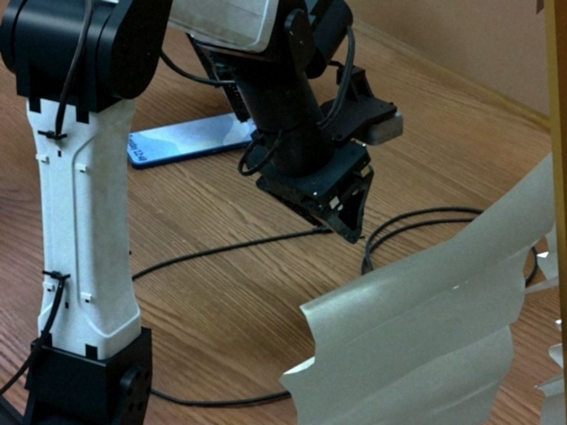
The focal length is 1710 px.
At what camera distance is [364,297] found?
58.8 centimetres

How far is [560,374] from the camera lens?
2.167 ft

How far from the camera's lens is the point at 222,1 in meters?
1.275

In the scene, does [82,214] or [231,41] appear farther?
[231,41]

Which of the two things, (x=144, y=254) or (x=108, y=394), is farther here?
(x=144, y=254)

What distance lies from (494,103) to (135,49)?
2.952ft

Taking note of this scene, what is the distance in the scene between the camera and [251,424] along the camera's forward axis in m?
1.467

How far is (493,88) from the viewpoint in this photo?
2.008 meters

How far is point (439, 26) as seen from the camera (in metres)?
2.055

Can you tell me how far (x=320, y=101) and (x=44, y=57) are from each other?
34.50 inches

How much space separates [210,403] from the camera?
1487mm

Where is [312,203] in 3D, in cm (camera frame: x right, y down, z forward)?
(2.5, -0.8, 147.7)

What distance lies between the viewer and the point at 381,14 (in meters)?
2.149

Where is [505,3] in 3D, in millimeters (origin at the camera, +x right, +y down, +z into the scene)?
(252, -237, 1939)

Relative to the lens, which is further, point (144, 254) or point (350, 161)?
point (144, 254)

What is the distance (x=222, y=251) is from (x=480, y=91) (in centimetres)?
44.9

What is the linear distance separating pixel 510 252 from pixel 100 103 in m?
0.570
